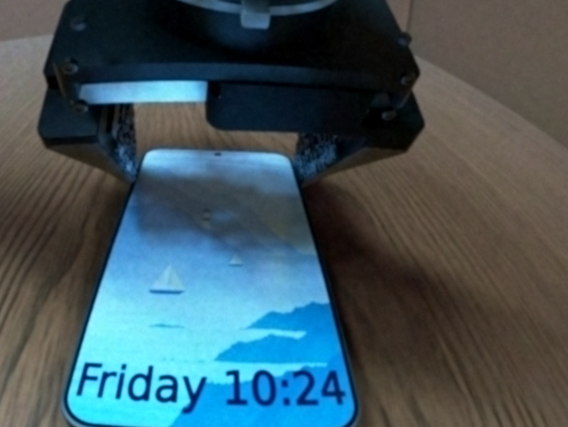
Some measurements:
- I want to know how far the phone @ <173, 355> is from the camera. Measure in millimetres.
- 107 mm
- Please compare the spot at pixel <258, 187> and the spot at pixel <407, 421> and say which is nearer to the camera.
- the spot at pixel <407, 421>
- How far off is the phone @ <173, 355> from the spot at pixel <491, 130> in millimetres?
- 347 mm
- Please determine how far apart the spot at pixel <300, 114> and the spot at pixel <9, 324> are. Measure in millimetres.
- 113 mm
